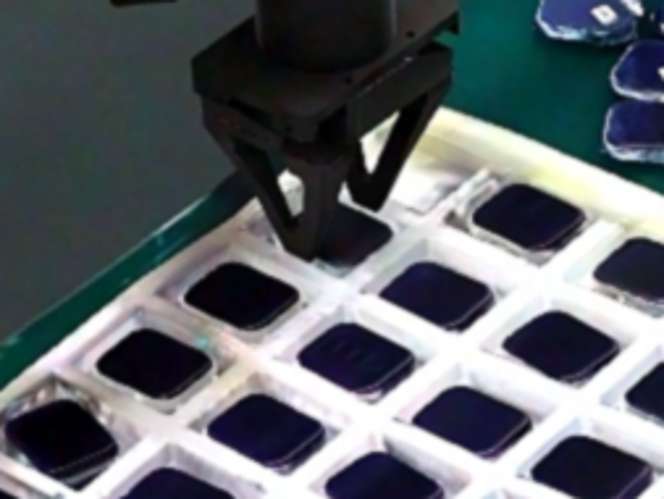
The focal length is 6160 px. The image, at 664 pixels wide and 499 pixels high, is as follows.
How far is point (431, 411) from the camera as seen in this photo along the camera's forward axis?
98.12 inches

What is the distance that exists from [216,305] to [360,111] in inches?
4.21

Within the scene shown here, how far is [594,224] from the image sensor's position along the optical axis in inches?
101.92

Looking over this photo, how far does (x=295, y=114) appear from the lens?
247.9 centimetres

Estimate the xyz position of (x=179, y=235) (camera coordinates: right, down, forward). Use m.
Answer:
(-0.066, -0.006, 2.674)

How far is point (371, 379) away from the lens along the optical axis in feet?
8.224

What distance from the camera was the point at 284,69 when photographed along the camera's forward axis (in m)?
2.504

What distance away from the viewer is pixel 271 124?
2511mm

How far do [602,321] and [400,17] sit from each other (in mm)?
151

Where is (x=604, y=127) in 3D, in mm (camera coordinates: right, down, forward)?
(121, -54, 2728)

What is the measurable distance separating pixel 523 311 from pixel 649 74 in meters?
0.227

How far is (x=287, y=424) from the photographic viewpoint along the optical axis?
2484mm

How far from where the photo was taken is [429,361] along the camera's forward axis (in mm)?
2518

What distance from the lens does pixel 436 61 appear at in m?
2.538

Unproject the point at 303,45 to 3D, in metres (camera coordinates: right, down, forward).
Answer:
(-0.012, -0.082, 2.494)

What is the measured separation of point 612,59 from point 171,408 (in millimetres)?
363
